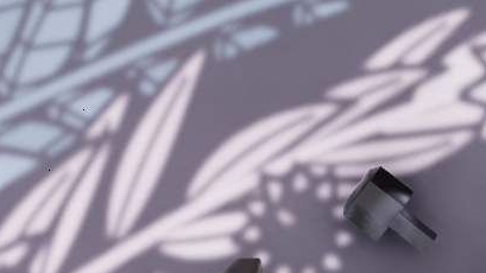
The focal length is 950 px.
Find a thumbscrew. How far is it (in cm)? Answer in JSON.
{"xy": [390, 195], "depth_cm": 14.6}
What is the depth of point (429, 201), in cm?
15.6
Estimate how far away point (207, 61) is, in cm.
16.1
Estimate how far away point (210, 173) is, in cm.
15.8
